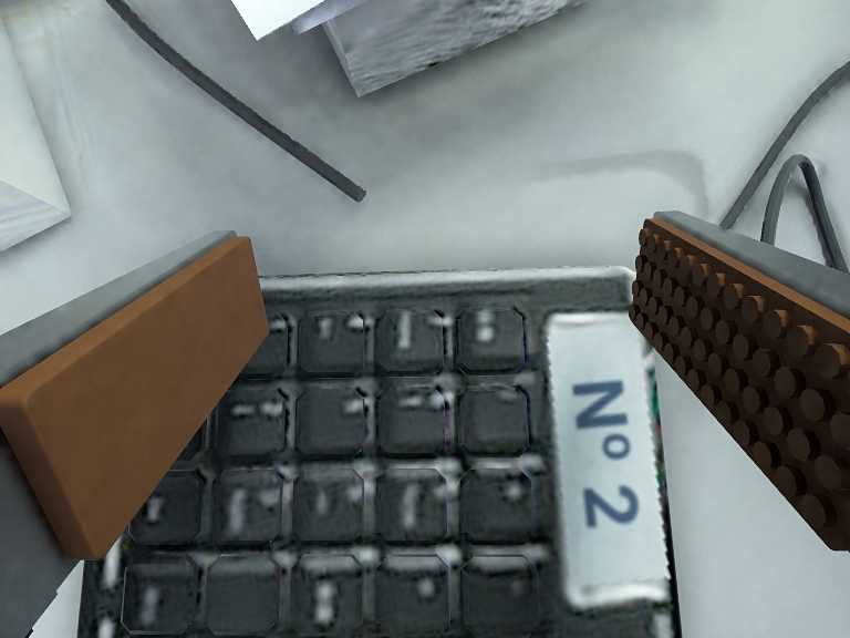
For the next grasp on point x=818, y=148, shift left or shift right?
Pretty sure it's right.
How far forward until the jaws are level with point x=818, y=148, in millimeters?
I'd say 51 millimeters.
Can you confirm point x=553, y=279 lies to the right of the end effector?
yes
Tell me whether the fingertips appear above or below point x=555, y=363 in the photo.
The fingertips appear above point x=555, y=363 in the photo.
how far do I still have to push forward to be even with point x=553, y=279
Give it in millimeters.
Roughly 17 millimeters.
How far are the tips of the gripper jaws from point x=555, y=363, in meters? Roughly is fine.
The fingertips are 0.04 meters from point x=555, y=363.
